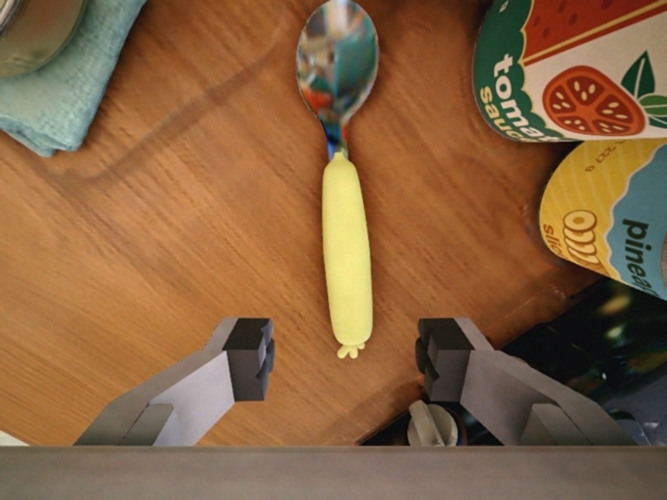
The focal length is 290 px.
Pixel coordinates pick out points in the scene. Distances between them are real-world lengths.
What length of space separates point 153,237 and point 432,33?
0.15 m

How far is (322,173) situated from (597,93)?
9.2 centimetres

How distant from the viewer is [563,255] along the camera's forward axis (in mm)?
142

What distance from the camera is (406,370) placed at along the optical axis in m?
0.17

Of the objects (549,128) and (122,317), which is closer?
(549,128)

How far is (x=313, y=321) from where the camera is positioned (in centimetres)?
15.4

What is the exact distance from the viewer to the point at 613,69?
0.225 ft

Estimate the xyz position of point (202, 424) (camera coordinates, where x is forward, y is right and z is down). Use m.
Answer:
(0.071, -0.032, 0.043)

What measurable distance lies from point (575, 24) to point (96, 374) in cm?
24.1

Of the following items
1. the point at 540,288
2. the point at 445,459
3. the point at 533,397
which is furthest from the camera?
the point at 540,288

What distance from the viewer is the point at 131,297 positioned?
0.464ft

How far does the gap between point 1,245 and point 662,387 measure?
0.990 ft

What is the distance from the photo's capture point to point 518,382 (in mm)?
63

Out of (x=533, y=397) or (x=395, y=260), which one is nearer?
(x=533, y=397)

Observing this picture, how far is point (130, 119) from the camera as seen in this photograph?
116 millimetres

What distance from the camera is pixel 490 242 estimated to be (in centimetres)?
14.7

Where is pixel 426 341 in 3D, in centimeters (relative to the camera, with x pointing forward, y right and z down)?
(8.5, 2.8, 2.7)
